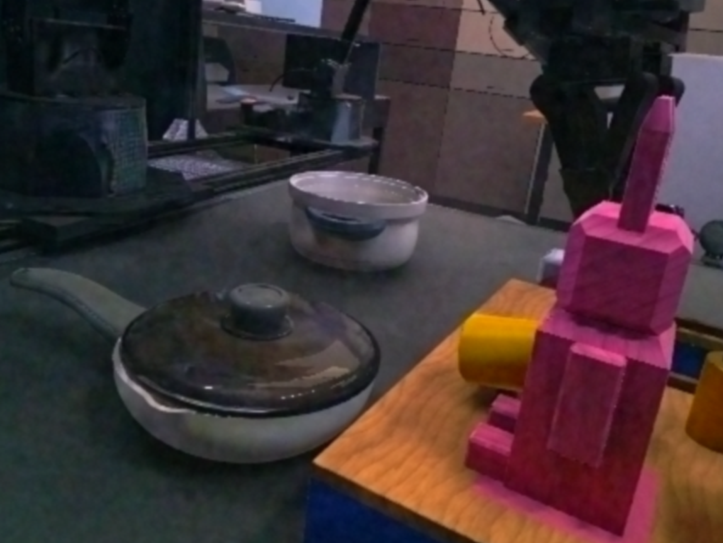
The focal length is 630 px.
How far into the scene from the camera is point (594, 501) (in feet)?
0.598

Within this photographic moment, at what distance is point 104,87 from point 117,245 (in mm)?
144

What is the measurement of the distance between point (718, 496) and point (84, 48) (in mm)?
497

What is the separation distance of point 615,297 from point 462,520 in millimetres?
74

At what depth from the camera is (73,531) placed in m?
0.217

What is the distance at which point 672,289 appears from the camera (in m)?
0.163

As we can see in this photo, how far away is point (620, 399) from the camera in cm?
17.2

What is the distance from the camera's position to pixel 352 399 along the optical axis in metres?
0.259

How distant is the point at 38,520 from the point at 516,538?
0.525 ft

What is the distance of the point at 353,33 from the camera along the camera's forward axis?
0.927 m

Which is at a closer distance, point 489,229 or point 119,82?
point 119,82

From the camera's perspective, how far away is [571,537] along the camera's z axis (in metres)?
0.179

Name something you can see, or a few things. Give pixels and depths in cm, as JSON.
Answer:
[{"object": "rabbit", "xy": [586, 419], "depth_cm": 17.2}, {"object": "round cooking pot", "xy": [357, 211], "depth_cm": 46.3}, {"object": "frying pan", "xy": [229, 440], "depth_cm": 23.7}, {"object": "round cookware", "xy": [226, 348], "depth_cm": 25.9}]

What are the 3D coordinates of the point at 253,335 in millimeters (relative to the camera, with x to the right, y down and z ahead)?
(-47, 27, 272)

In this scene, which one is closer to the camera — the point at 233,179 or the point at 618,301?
the point at 618,301

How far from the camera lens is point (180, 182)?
576 mm

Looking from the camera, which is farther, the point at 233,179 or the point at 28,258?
the point at 233,179

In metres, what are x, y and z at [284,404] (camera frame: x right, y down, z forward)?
(-0.029, 0.049, 0.239)
